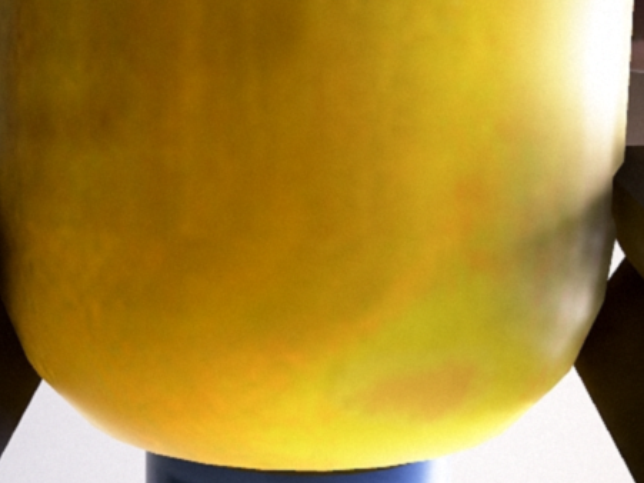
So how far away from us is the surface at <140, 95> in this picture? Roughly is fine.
7 cm
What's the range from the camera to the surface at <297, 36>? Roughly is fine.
7 cm
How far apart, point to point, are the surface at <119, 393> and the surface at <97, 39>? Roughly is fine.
3 cm
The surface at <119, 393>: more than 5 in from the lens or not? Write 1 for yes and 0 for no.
0
